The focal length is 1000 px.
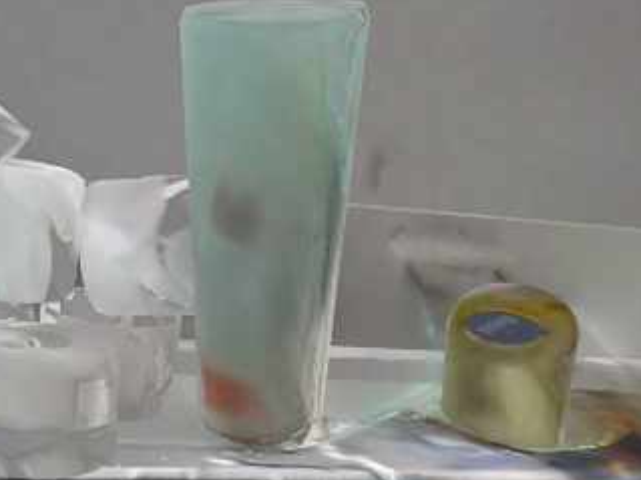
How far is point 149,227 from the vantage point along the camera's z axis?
0.419m

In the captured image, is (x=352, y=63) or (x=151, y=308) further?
(x=151, y=308)

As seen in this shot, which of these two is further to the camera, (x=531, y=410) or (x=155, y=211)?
(x=531, y=410)

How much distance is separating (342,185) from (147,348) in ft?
0.360

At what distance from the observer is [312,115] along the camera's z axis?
380 mm

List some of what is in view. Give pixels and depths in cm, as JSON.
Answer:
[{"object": "yellow container", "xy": [515, 348], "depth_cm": 45.3}]

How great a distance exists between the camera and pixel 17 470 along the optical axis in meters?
0.366

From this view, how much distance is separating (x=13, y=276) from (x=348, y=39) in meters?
0.172

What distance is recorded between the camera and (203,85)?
38.3 cm

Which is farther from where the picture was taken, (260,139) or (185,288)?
(185,288)

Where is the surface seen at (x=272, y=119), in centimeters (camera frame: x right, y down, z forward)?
(-1.8, -4.6, 37.6)

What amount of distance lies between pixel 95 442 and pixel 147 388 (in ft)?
0.185

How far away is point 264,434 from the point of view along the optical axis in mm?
423

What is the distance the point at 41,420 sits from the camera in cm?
36.4

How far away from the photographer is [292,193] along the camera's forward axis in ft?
1.273

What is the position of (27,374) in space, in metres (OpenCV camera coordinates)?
(-0.107, 0.049, 0.360)

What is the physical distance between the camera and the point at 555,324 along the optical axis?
45.9cm

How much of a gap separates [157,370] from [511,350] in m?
0.157
